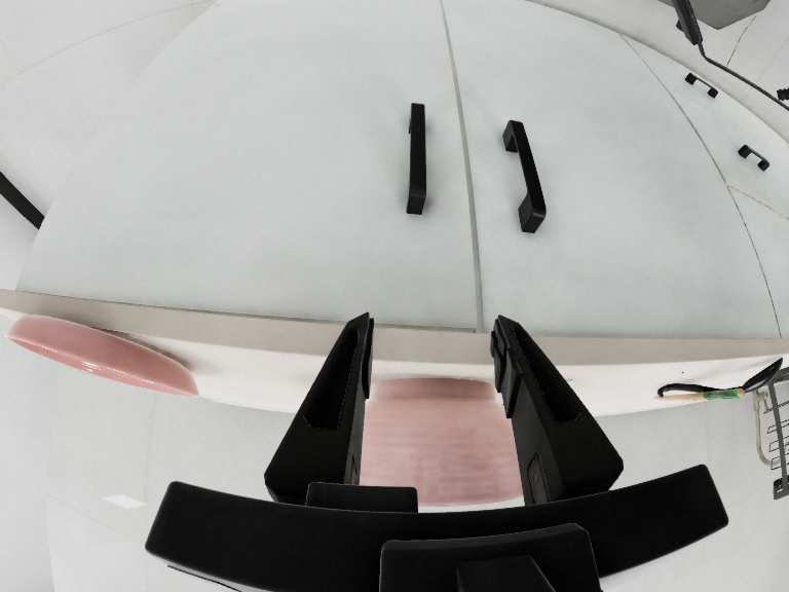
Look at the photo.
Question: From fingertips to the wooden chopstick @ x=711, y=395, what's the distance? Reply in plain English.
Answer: About 12.7 inches straight-line.

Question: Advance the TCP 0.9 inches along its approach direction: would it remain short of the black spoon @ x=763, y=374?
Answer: yes

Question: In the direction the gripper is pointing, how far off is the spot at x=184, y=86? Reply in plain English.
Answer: Approx. 10.1 inches.

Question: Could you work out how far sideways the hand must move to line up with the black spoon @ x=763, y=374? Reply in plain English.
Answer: 14.3 inches to the right or so.

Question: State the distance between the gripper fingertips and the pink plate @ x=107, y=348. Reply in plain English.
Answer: Something like 7.2 inches.

